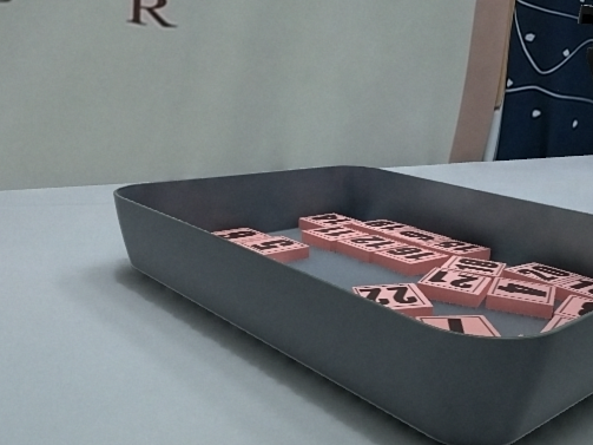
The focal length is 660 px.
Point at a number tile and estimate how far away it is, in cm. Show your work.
Position in the image: (318, 237)
Edges: (305, 242), (367, 233)
Size in pixels = sqrt((367 - 305)^2 + (242 - 233)^2) = 63 px
Real size: about 3.8 cm
Depth = focal length * real size / size in pixels = 660 * 3.8 / 63 = 39.8 cm
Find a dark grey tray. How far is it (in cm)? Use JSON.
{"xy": [311, 295], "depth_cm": 22.8}
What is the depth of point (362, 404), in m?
0.228
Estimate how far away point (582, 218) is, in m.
0.350
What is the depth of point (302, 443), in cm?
20.3
